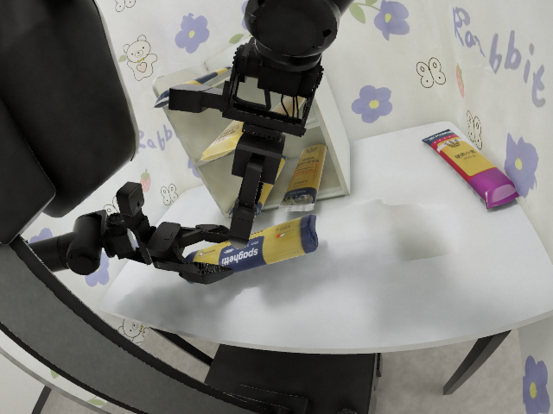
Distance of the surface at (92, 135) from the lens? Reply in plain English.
Along the camera's viewing axis, the surface at (92, 135) is 20.8 centimetres out.
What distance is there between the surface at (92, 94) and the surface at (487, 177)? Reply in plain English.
Taking depth into account, the surface at (92, 94) and the surface at (487, 177) are 59.2 centimetres apart.
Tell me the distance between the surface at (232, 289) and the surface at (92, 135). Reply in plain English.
Taking depth into account, the surface at (232, 289) and the surface at (92, 135) are 34.0 centimetres apart.
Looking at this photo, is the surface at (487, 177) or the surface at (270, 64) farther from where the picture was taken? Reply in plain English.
Measured from the camera, the farther of the surface at (487, 177) and the surface at (270, 64) is the surface at (487, 177).
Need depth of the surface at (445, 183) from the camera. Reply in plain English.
The surface at (445, 183) has a depth from the camera of 40.1 centimetres.
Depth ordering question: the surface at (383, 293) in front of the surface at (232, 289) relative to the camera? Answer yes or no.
Yes.
